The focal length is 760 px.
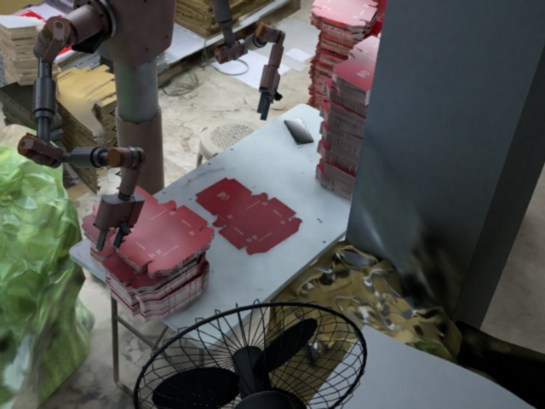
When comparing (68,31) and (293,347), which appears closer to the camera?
(293,347)

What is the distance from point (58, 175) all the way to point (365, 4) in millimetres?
1549

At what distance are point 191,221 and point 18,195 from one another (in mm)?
756

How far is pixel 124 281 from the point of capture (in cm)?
222.2

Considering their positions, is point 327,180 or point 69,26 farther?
point 327,180

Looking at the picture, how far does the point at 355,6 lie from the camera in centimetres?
340.4

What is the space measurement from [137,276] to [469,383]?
981mm

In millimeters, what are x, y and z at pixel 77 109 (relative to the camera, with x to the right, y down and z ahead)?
(-934, -456, 3689)

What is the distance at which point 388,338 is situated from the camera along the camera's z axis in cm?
199.1

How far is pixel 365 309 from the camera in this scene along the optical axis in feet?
8.07

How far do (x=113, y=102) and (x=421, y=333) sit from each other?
2.06m

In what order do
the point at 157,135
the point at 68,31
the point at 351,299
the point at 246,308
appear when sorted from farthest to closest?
the point at 157,135
the point at 351,299
the point at 68,31
the point at 246,308

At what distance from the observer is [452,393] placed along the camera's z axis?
187.1 cm

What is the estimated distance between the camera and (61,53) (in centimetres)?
390.0

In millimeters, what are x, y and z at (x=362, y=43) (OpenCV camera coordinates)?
(317, -567, 2689)

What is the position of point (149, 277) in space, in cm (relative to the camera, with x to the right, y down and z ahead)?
(-36.0, 21.3, 224.1)

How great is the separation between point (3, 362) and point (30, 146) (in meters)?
0.83

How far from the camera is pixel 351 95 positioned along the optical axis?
8.283 feet

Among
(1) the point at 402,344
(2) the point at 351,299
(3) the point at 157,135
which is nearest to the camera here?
(1) the point at 402,344

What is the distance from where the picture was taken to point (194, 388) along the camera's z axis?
57.44 inches

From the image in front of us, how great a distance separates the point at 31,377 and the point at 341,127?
1450 mm

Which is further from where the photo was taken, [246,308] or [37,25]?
[37,25]

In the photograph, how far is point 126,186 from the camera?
215.2 centimetres
